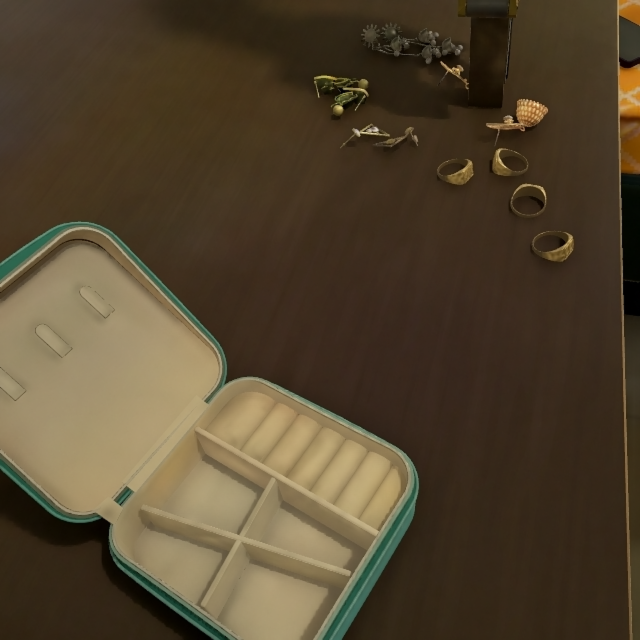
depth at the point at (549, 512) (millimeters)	289
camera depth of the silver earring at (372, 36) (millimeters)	512
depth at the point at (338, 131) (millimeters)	463
